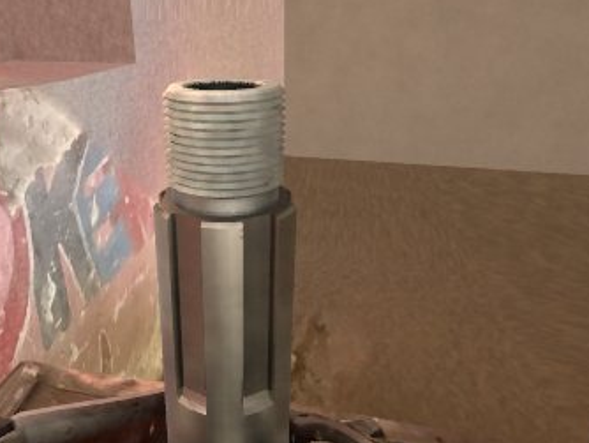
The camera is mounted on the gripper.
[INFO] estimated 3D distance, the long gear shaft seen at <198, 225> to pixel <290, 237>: 1.3 centimeters
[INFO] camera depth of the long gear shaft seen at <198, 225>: 6.7 centimeters
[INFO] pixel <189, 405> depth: 7.8 centimeters
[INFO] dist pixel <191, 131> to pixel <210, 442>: 4.7 centimeters
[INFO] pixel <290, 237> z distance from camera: 7.2 centimeters
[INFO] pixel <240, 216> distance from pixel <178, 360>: 2.5 centimeters
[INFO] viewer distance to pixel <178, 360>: 7.6 centimeters
